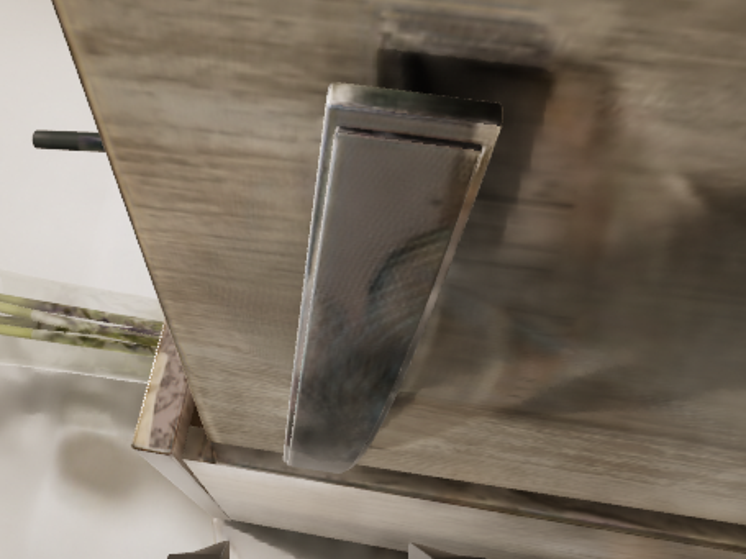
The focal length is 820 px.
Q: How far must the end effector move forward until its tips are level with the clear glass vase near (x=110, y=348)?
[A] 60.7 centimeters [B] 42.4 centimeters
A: [B]
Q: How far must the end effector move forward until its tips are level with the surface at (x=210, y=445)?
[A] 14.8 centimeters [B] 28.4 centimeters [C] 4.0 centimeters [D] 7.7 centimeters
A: [A]
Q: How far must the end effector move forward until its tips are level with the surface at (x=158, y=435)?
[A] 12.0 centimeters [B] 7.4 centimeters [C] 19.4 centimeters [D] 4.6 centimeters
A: [A]
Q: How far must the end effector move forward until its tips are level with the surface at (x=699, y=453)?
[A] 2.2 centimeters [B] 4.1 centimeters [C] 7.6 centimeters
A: [B]
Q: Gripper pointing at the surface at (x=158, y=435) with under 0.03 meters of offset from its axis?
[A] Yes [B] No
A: [B]
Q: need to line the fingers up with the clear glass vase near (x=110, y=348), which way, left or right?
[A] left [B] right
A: [A]
